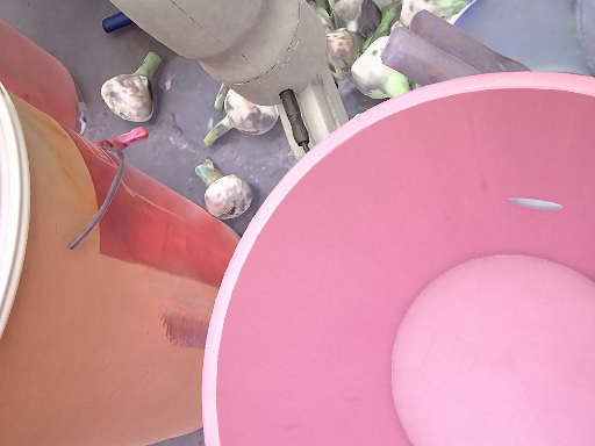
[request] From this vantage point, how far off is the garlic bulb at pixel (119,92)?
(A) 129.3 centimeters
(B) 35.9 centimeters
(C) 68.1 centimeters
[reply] C
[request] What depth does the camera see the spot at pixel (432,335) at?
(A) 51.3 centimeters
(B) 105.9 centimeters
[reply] A
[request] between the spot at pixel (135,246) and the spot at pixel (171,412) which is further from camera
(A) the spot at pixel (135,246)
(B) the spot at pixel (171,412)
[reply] B
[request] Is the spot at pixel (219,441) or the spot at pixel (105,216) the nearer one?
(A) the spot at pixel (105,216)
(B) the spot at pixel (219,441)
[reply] B
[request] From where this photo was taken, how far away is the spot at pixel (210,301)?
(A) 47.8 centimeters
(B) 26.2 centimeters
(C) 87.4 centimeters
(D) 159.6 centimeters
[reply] A
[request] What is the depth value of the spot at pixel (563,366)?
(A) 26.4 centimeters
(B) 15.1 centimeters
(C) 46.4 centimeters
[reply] C
